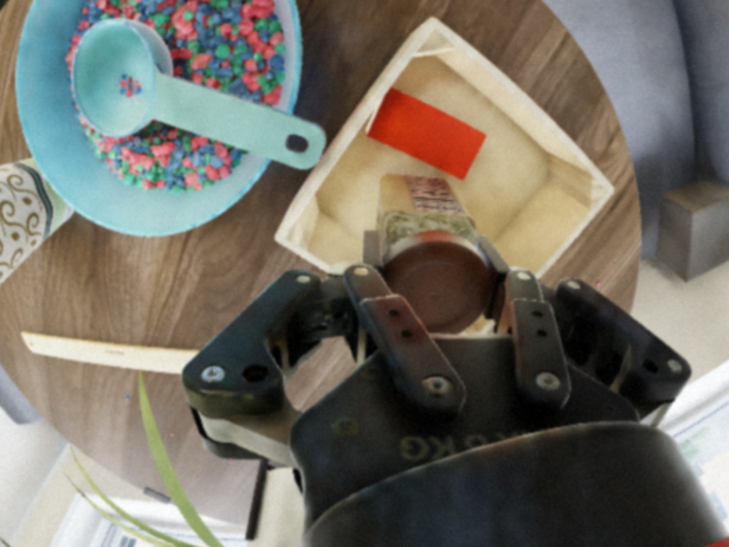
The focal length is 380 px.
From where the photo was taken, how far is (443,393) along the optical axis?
70mm

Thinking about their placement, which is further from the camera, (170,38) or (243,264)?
(243,264)

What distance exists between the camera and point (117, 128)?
15.8cm

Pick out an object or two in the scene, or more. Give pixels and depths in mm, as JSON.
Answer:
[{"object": "blue bowl", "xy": [164, 217], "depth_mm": 182}, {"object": "green plant", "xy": [268, 510], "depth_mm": 308}, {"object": "teal measuring scoop", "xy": [136, 64], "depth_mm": 157}, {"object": "light wooden strip", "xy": [154, 357], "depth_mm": 305}]

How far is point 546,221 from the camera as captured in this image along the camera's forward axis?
20.8 centimetres

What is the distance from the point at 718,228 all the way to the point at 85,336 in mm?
1349

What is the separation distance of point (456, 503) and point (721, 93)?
3.870ft

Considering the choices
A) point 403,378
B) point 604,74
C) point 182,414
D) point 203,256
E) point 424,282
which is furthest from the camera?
point 604,74

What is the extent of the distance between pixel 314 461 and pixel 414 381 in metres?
0.025

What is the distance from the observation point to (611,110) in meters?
0.203

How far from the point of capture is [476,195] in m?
0.232

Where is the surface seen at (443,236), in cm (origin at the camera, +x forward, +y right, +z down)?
(13.3, 2.9, -1.3)

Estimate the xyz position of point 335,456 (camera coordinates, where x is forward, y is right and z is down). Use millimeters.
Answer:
(64, -5, 34)

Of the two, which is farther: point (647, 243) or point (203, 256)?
point (647, 243)

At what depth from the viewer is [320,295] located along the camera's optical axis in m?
0.117

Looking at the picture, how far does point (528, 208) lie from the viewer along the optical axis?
0.759ft

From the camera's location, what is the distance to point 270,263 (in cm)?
26.0

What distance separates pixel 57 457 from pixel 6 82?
179.4 cm
